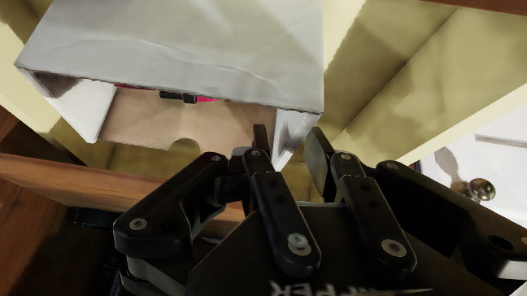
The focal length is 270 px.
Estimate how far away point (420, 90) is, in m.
0.177
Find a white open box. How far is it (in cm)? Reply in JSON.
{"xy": [87, 40], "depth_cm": 13.4}
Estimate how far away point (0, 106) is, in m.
0.240
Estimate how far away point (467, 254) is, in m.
0.085
